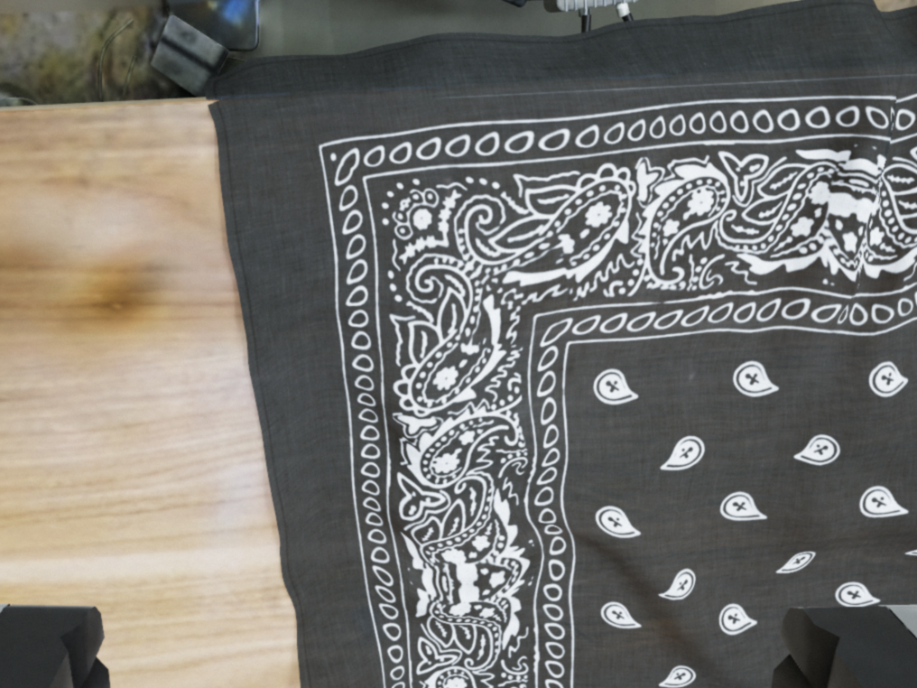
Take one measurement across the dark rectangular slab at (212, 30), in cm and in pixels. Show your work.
Real size ≈ 12.2 cm
Edge pixels: (163, 30), (260, 30)
Apparent size = 260 - 163 = 97 px
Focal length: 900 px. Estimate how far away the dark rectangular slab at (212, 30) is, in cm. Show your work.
Distance from the camera = focal length * real size / apparent size = 900 * 12.2 / 97 = 113.2 cm
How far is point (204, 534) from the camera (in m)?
0.449
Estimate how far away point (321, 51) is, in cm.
119.3
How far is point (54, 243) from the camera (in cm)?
39.5
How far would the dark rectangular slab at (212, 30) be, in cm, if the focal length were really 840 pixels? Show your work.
Distance from the camera = focal length * real size / apparent size = 840 * 12.2 / 97 = 105.6 cm
